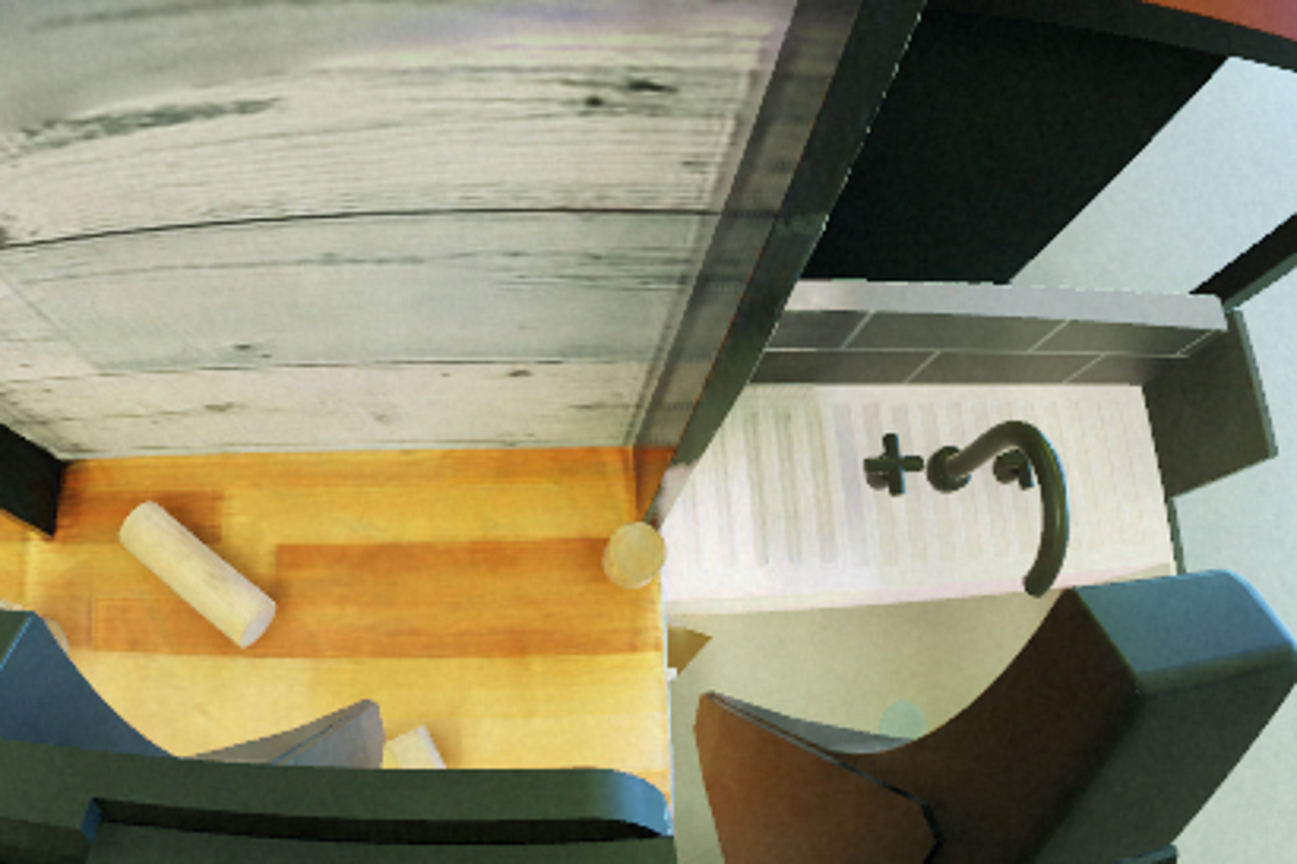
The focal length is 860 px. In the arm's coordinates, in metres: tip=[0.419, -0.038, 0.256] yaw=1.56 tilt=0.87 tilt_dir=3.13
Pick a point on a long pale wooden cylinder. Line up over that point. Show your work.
Long pale wooden cylinder: pixel (242, 602)
Where the gripper would land: (532, 704)
Error right in the picture: about -0.141 m
Error up in the picture: about 0.047 m
Picture right, in the arm's axes = (cos(yaw), sin(yaw)) = (cos(1.56), sin(1.56)) = (0.011, 1.000)
Picture up, in the arm's axes = (-sin(yaw), cos(yaw)) = (-1.000, 0.011)
Move = error right * picture right + error up * picture up = -0.141 * (0.011, 1.000) + 0.047 * (-1.000, 0.011) = (-0.049, -0.140) m
Goal = tip + move = (0.419, -0.038) + (-0.049, -0.140) = (0.370, -0.178) m
Distance to move = sqrt((-0.049)^2 + (-0.140)^2) = 0.148 m
Lined up before moving (within 0.02 m)? 0.148 >= 0.02, so no
